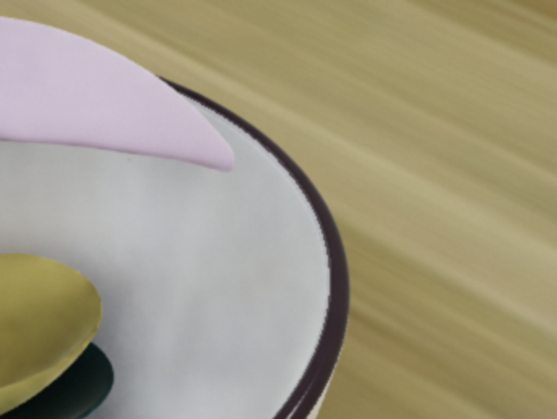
Q: Can you tell if the point at (x=135, y=145) is more than 0.09 m away from the camera?
A: Yes
Q: Can you tell if the point at (x=458, y=215) is more than 0.6 m away from the camera?
A: No
Q: Can you tell if the point at (x=163, y=413) is more than 0.5 m away from the camera?
A: No
